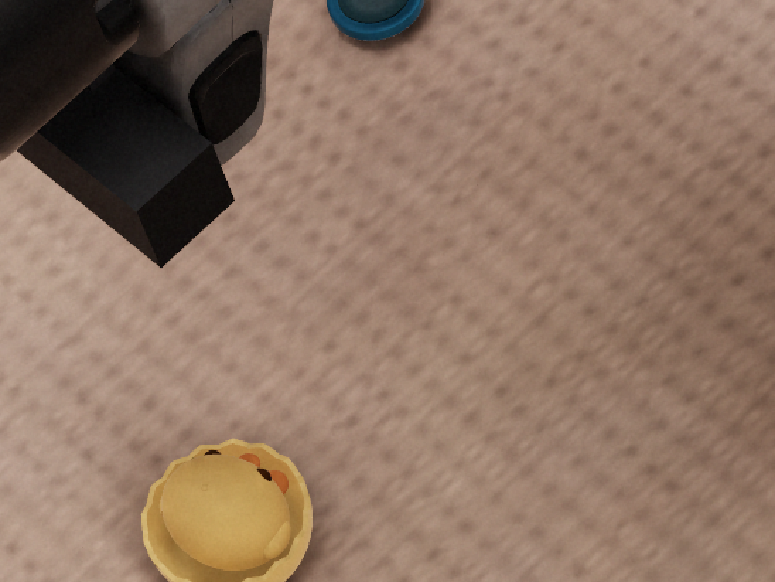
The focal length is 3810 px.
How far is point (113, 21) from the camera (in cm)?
87.6
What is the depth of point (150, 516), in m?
1.044
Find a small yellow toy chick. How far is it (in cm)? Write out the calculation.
Pixel: (210, 499)
Endpoints: (160, 510), (288, 510)
Apparent span = 288 - 160 = 128 px
True span: about 3.4 cm
Distance = focal length * true span / apparent span = 3810 * 3.4 / 128 = 101.2 cm
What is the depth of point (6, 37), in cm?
85.4
